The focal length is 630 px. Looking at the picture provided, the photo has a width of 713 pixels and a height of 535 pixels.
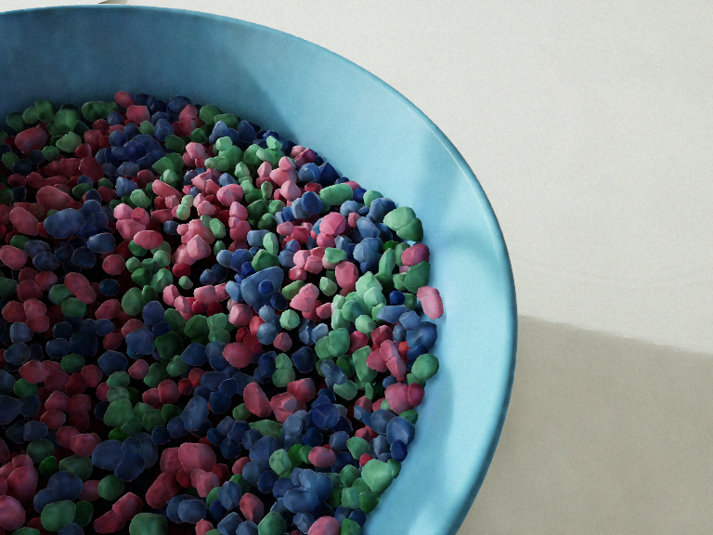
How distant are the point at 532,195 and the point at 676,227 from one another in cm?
5.3

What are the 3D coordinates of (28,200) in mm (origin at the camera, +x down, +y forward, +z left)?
(-18, 173, 90)

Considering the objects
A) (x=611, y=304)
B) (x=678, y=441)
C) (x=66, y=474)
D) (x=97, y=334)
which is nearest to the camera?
(x=66, y=474)

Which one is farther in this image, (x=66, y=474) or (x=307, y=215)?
(x=307, y=215)

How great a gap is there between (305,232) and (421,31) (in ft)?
0.614

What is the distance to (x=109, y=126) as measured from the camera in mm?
181

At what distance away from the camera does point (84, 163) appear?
17.0 centimetres

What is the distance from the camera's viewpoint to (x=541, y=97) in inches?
10.94

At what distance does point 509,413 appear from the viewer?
0.585 ft

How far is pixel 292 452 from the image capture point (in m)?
0.129

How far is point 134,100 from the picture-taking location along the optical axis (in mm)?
183

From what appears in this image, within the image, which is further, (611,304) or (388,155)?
(611,304)

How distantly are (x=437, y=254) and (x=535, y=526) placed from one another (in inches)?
2.92

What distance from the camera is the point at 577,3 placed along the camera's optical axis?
335 mm

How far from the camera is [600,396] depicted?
7.25 inches

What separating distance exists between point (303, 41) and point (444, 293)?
79 mm

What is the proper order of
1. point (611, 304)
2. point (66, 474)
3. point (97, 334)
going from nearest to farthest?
point (66, 474) < point (97, 334) < point (611, 304)

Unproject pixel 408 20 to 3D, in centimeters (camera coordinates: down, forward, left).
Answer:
(-12.1, 31.1, -2.5)

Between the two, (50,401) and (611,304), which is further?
(611,304)

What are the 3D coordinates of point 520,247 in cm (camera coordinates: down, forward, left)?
(-0.7, 22.0, -5.7)

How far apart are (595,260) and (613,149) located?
65mm

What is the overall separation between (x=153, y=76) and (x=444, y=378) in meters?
0.121

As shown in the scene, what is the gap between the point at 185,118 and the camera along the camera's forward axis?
179 millimetres
